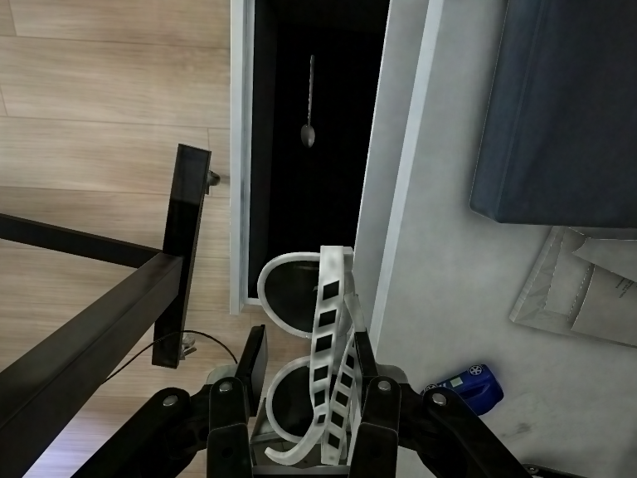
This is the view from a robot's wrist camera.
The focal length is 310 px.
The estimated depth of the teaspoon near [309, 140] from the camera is 24.8 in.
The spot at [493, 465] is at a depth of 3.5 in.
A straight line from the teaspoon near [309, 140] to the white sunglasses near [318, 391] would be 22.0 in long.
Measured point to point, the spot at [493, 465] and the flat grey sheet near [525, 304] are 7.7 in apart.
